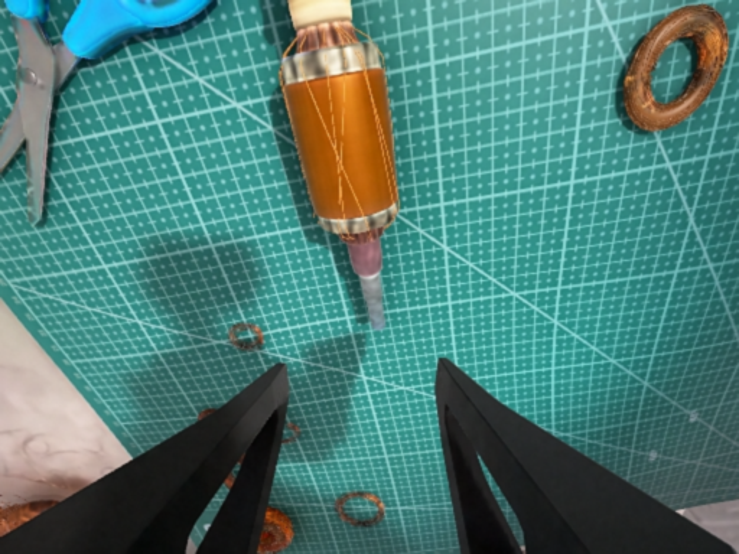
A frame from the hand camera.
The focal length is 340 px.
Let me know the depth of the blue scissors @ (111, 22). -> From the lens, the blue scissors @ (111, 22) is about 0.109 metres away.
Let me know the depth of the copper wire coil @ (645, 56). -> From the lens, the copper wire coil @ (645, 56) is about 0.115 metres away.
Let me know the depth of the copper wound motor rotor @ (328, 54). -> From the lens, the copper wound motor rotor @ (328, 54) is about 0.093 metres away.
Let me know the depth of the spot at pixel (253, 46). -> From the lens, the spot at pixel (253, 46) is about 0.118 metres away.
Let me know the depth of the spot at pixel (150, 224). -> From the lens, the spot at pixel (150, 224) is about 0.148 metres away.
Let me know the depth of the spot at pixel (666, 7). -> From the lens, the spot at pixel (666, 7) is about 0.113 metres away.
